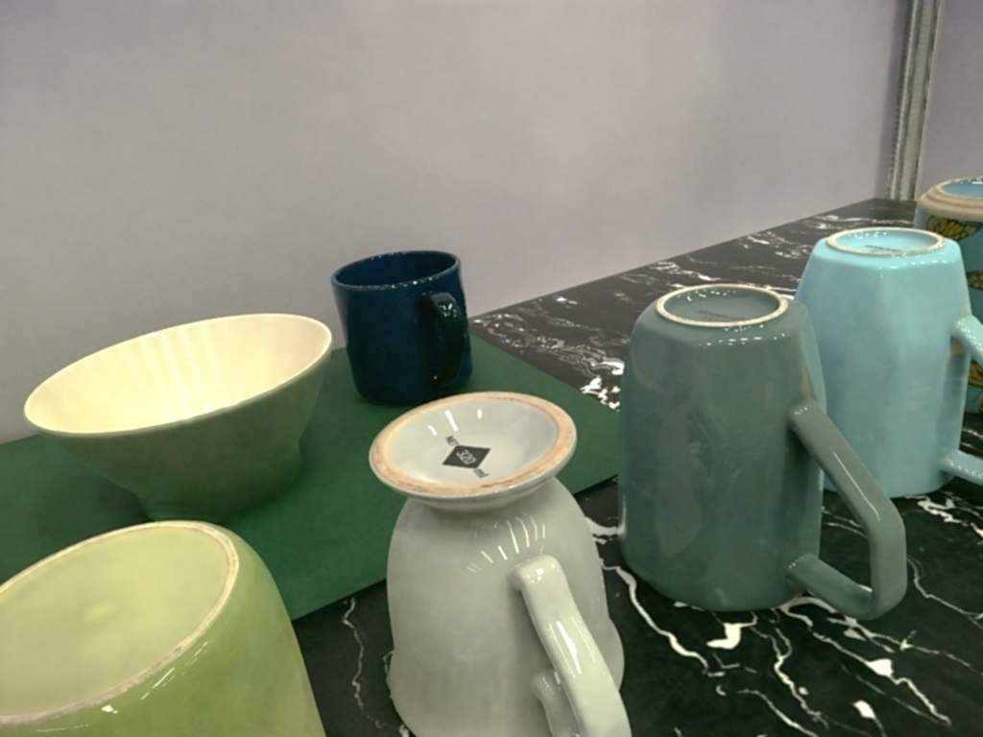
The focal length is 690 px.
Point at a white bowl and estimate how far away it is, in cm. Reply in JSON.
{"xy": [144, 404], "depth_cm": 41.4}
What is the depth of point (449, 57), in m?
0.582
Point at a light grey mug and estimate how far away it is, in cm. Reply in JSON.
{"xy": [498, 565], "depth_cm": 20.5}
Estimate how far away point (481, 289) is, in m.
0.665
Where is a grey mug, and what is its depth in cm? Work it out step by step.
Pixel: (697, 523)
Endpoints: (762, 287), (762, 609)
Apparent span = 609 - 287 = 322 px
Actual span: about 12.4 cm
Distance = focal length * actual span / apparent span = 690 * 12.4 / 322 = 26.6 cm
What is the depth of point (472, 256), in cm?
65.0
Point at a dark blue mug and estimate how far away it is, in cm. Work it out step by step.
Pixel: (424, 325)
Endpoints: (341, 335), (467, 319)
Apparent span = sqrt((467 - 341)^2 + (335 - 319)^2) = 127 px
Actual span: about 8.5 cm
Distance = focal length * actual span / apparent span = 690 * 8.5 / 127 = 46.2 cm
